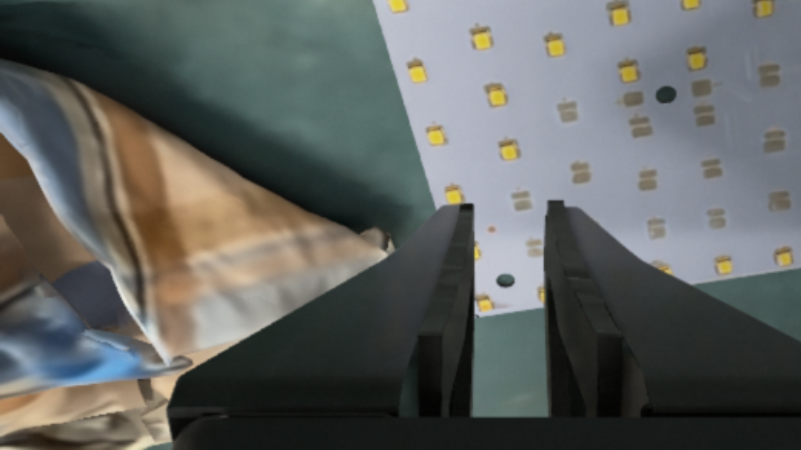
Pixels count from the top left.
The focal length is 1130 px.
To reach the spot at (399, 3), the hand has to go left.
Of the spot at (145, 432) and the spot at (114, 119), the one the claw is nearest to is the spot at (114, 119).
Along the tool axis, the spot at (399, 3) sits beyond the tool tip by 47mm.
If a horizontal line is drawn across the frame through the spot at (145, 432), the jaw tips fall above it.
